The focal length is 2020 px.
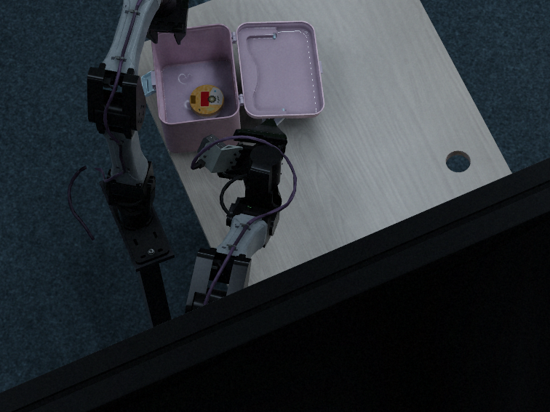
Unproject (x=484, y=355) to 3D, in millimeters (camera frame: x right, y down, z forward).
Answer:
(246, 176, 2368)

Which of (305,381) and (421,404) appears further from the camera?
(421,404)

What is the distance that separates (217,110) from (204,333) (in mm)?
1939

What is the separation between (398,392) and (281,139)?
140.0 centimetres

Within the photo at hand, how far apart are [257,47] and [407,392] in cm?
171.6

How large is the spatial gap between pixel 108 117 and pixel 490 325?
1.45 meters

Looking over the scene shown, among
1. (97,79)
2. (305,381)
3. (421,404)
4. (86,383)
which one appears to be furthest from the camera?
(97,79)

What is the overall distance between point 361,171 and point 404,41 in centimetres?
31.6

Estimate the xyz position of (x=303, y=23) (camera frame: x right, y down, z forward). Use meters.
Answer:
(0.057, -0.364, 4.033)

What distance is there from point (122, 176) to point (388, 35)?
0.68 m

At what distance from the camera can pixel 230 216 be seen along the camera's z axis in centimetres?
363.4

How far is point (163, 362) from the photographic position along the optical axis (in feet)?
6.89

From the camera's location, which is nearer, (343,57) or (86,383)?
(86,383)

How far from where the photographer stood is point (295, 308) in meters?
2.12

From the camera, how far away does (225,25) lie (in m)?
4.16

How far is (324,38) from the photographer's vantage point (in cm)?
412.9

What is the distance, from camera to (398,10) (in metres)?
4.15

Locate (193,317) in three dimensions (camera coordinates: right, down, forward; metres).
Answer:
(-0.085, 0.117, 2.122)

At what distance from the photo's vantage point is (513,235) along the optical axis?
217.2cm

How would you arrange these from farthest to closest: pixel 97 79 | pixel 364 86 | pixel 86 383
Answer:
pixel 364 86
pixel 97 79
pixel 86 383

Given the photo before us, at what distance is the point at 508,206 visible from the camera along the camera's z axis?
2165 millimetres

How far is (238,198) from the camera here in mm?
3660

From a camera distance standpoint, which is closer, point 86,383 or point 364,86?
point 86,383
